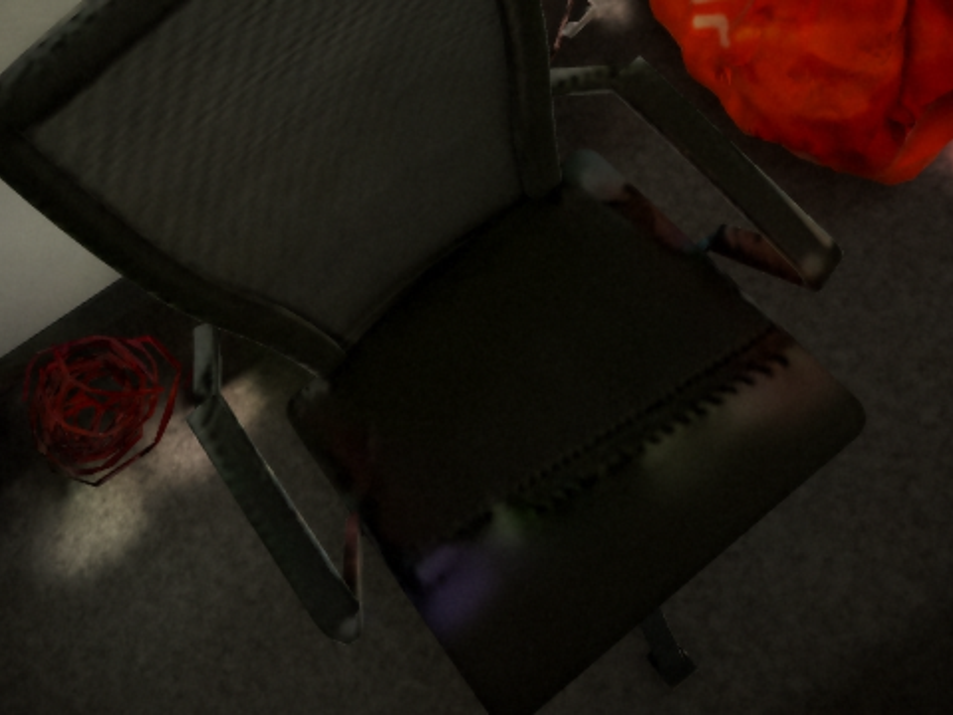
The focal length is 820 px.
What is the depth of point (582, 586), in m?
0.85
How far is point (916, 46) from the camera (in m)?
1.09
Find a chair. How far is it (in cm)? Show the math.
Location: (564, 509)
Edges: (214, 466), (695, 109)
Apparent span = sqrt((695 - 214)**2 + (466 - 109)**2) = 599 px
True span ~ 57.6 cm
Distance from the camera = focal length * true span / apparent span = 820 * 57.6 / 599 = 78.9 cm
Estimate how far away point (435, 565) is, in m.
0.89
